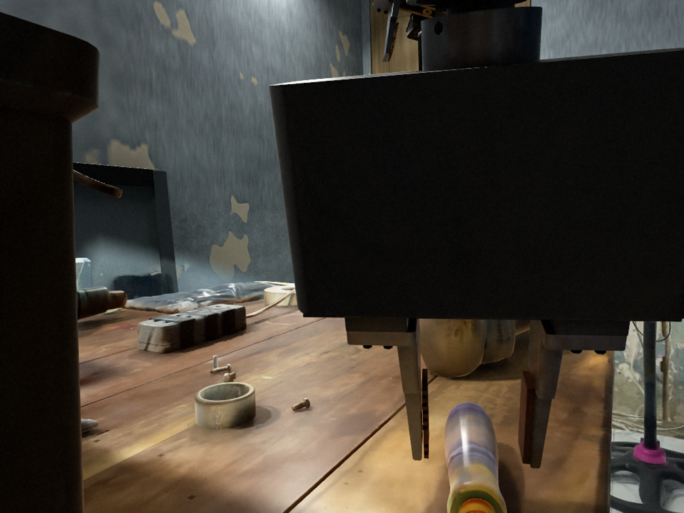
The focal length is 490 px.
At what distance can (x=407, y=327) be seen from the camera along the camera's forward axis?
0.186 m

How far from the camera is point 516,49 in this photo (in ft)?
0.476

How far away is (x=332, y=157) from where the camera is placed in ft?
0.523

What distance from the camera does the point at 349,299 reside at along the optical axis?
0.177m

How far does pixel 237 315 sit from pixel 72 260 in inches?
16.53

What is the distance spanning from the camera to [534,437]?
204 mm

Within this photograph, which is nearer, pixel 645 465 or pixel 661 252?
pixel 661 252

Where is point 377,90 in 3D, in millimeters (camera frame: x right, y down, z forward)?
(11, -51, 149)

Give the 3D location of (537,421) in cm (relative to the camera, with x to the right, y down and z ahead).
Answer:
(8.0, 6.8, 20.0)

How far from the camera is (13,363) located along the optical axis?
0.151m

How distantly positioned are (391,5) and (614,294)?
45.0cm

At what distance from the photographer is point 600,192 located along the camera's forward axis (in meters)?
0.148

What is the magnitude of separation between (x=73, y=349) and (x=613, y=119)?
0.617ft

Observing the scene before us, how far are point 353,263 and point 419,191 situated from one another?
35 millimetres

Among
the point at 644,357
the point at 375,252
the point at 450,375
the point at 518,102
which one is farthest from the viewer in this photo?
the point at 644,357

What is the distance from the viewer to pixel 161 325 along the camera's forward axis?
50.2cm

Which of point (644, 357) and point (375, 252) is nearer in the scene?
point (375, 252)
